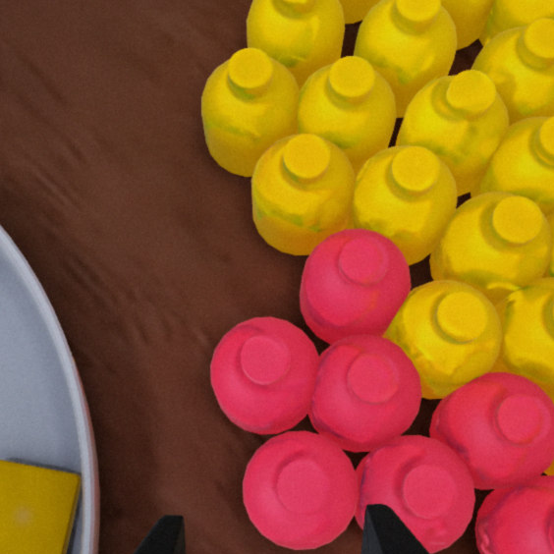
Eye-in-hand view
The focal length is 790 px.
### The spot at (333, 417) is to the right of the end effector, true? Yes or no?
Yes

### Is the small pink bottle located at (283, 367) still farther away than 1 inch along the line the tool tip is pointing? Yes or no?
Yes

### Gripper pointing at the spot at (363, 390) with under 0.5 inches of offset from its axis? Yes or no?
No

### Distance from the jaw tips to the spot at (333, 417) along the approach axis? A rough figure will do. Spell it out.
Three inches

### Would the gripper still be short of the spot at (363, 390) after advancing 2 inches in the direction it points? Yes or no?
Yes

